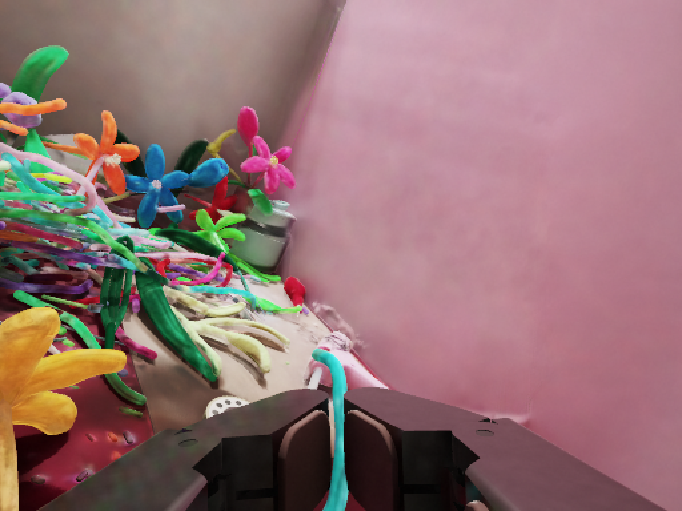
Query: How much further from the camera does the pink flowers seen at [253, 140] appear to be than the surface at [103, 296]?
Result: I'd say 25 centimeters.
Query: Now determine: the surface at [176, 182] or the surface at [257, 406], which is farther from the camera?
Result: The surface at [176, 182] is farther.
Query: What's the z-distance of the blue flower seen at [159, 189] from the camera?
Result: Depth: 49 centimeters.
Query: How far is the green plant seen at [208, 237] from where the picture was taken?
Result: It's about 52 centimeters away.
